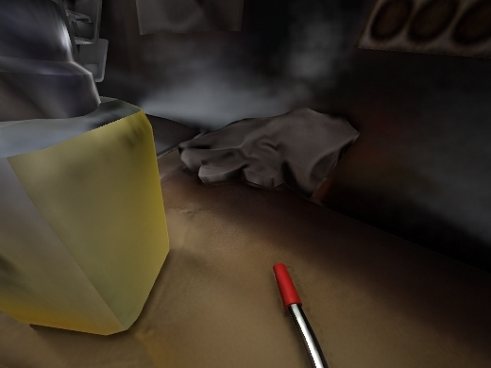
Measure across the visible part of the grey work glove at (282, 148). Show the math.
Real size ~ 14.3 cm
Endpoints: (200, 136), (341, 157)
Size in the image = sqrt((341 - 200)**2 + (157 - 136)**2) = 143 px
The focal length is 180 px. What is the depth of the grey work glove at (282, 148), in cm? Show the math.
Depth = focal length * real size / size in the image = 180 * 14.3 / 143 = 18.0 cm
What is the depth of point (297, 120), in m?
0.165
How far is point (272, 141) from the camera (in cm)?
18.3
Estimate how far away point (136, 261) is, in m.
0.068
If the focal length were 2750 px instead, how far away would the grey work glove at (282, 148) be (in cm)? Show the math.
Depth = focal length * real size / size in the image = 2750 * 14.3 / 143 = 275.0 cm
